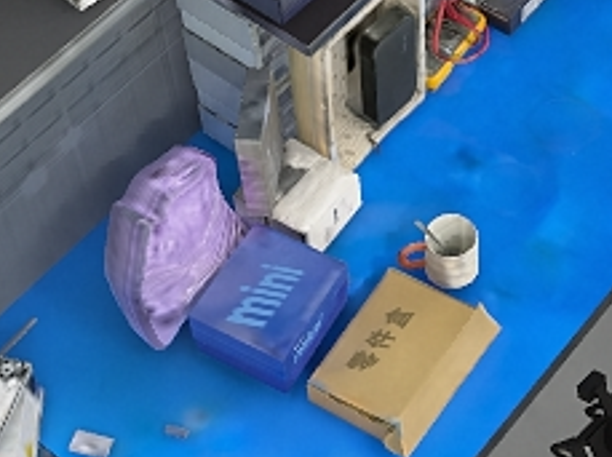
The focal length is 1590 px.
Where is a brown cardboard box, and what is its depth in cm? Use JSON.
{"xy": [380, 378], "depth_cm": 230.7}
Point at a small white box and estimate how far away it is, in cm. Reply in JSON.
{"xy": [306, 223], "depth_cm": 246.0}
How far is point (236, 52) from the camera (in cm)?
243.8
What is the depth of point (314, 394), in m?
2.33
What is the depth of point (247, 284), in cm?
237.5
